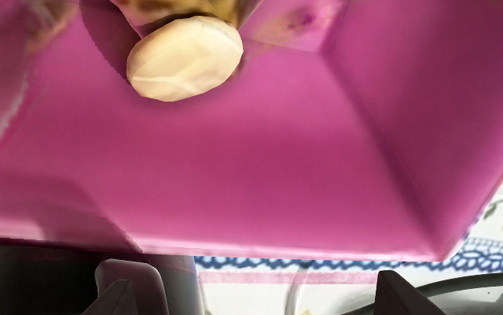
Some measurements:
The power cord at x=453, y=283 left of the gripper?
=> No.
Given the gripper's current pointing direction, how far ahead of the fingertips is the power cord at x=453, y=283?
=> 4.5 in.
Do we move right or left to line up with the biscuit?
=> Left.
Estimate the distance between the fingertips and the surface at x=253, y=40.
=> 5.9 in.
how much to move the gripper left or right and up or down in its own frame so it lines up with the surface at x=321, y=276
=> Right by 1.8 in, then down by 6.0 in.
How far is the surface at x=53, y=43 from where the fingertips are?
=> 5.5 in.
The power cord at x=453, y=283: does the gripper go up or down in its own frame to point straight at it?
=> Down.
